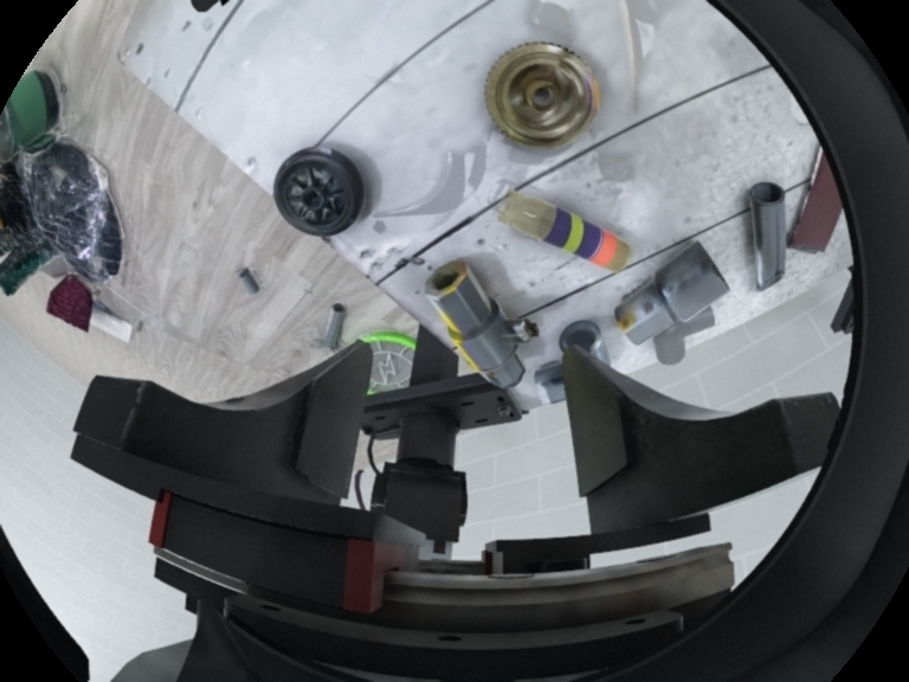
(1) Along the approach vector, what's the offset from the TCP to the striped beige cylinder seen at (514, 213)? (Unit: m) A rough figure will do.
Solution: 0.08 m
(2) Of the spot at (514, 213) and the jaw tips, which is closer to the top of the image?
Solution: the spot at (514, 213)
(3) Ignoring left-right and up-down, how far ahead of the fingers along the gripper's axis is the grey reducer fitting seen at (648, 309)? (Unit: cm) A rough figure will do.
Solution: 6 cm
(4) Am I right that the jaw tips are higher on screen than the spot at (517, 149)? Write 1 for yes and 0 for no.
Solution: 0
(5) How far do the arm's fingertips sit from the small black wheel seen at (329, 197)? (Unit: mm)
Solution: 118 mm
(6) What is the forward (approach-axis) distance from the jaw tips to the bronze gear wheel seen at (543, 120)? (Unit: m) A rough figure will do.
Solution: 0.10 m
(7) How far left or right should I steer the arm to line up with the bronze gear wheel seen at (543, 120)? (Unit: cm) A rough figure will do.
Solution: 4 cm right
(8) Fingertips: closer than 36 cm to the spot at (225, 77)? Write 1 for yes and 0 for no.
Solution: 1
